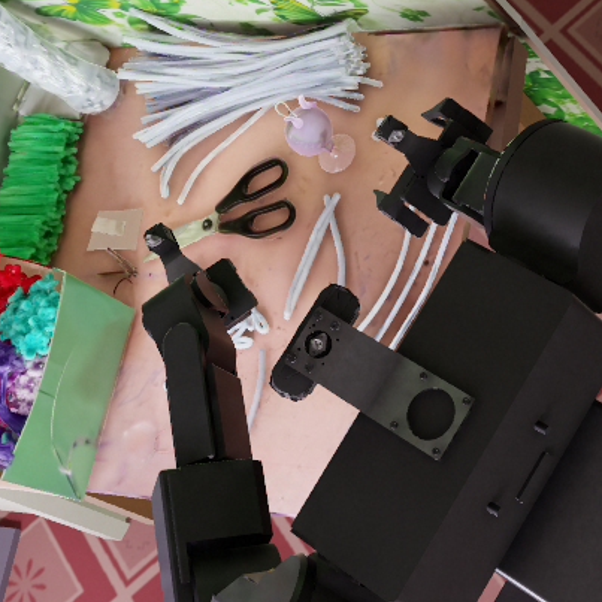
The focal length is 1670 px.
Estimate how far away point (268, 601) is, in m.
1.266
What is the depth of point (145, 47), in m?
2.126
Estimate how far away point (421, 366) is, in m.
1.263
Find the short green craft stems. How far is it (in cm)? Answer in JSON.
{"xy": [29, 230], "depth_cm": 211.0}
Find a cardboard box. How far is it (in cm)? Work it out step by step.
Position in the image: (50, 456)
Edges: (34, 492), (67, 273)
Size in the image = sqrt((67 - 34)^2 + (492 - 273)^2) = 221 px
Real size: about 24.9 cm
Depth = focal length * real size / size in the image = 1670 * 24.9 / 221 = 188.2 cm
